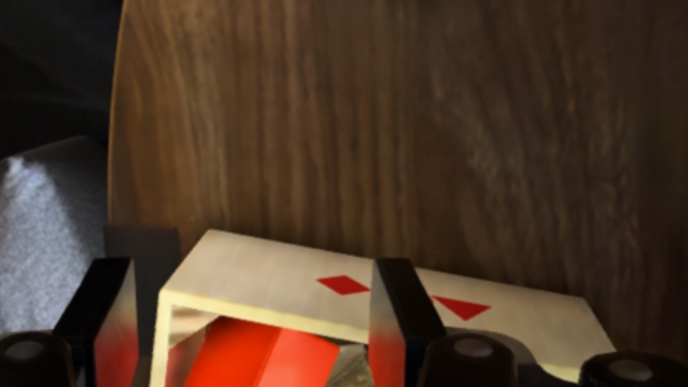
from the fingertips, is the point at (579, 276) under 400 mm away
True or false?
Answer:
true
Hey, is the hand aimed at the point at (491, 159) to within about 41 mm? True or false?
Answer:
false
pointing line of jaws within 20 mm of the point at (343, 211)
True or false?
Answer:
false
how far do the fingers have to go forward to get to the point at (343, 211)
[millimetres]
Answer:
125 mm
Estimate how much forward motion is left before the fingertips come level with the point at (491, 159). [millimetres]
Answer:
118 mm
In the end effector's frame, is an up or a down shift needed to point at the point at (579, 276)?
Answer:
down
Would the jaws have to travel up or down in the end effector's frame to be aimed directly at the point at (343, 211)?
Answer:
down
